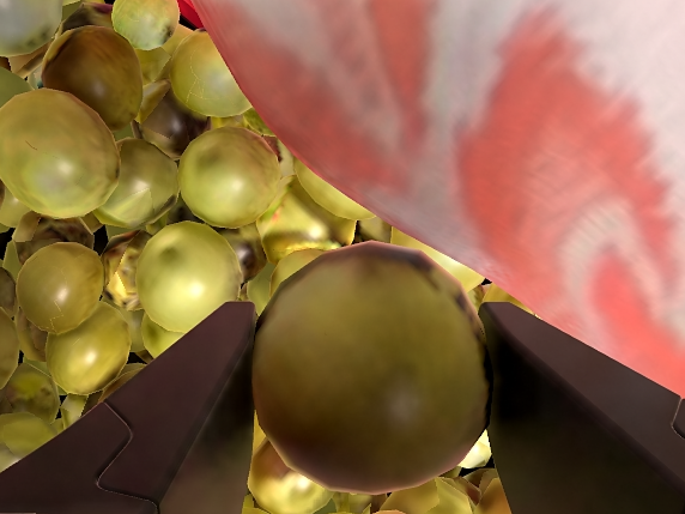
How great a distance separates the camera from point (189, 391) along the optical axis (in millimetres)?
78

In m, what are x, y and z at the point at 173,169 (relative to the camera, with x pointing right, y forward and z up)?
(-0.054, 0.248, 0.028)

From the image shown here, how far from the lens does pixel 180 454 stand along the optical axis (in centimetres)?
6.6

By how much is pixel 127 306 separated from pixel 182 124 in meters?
0.060

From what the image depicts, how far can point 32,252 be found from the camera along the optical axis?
0.252 m

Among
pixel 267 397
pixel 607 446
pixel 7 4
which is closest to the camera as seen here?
pixel 607 446

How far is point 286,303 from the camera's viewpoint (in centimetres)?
9.6

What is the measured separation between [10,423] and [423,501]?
0.453ft

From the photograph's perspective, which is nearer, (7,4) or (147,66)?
(7,4)

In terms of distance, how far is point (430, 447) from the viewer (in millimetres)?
92

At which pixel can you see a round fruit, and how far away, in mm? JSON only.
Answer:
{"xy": [398, 404], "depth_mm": 89}

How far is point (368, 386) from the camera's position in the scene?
0.291ft

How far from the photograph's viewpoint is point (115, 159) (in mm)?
218

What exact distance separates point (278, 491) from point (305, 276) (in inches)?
7.45

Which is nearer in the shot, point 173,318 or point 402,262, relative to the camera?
point 402,262

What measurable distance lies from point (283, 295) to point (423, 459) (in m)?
0.026

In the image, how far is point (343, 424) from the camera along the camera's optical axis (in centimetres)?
9.0

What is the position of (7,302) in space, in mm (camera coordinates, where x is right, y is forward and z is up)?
(-114, 267, -15)
